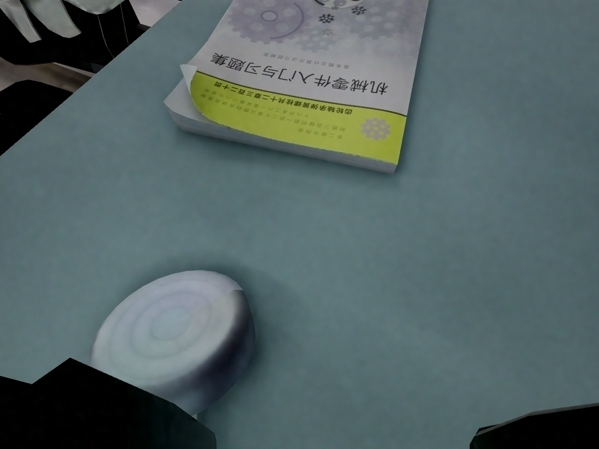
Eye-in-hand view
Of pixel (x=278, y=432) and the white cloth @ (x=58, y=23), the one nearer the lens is pixel (x=278, y=432).
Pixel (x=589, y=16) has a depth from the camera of 31.6 cm.
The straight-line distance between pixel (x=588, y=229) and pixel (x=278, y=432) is 23.7 cm.
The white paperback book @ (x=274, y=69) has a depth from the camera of 27.4 cm.
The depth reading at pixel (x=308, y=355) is 18.7 cm.
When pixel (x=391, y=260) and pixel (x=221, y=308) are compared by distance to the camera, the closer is pixel (x=221, y=308).
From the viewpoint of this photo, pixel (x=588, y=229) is 21.5 cm away.
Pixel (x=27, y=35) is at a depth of 54.1 cm.
